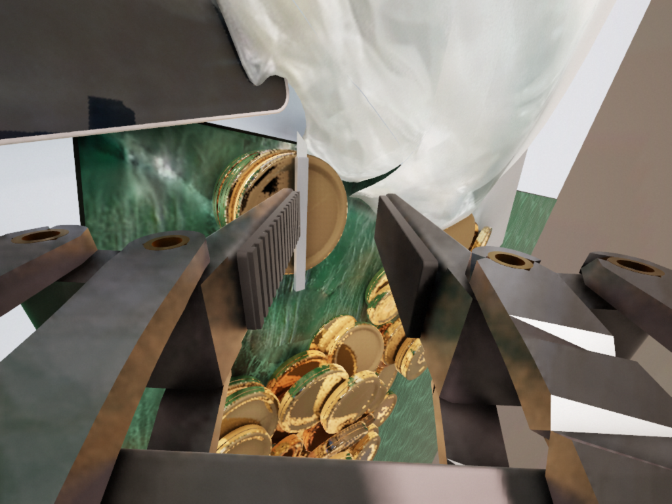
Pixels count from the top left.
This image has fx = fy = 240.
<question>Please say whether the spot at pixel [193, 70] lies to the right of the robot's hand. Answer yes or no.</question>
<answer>no</answer>
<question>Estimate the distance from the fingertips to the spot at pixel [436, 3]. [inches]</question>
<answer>About 4.7 inches straight-line.</answer>
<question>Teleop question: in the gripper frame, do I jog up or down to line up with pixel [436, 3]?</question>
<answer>It's up.</answer>
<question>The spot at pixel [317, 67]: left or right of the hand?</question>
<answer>The spot at pixel [317, 67]? left.</answer>
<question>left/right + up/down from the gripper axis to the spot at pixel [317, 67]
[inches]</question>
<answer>Shift 0.5 inches left and 2.6 inches up.</answer>
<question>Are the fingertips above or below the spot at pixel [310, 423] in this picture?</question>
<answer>The fingertips appear above the spot at pixel [310, 423] in the picture.</answer>
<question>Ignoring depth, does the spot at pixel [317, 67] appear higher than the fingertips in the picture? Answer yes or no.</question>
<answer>Yes.</answer>
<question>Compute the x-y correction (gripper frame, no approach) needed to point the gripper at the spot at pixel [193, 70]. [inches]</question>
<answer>Shift 2.8 inches left and 2.4 inches up.</answer>
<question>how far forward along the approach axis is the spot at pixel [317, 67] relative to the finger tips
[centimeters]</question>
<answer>5.6 centimeters from the fingertips.</answer>
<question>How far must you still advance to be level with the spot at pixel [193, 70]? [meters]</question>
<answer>Still 0.037 meters.</answer>
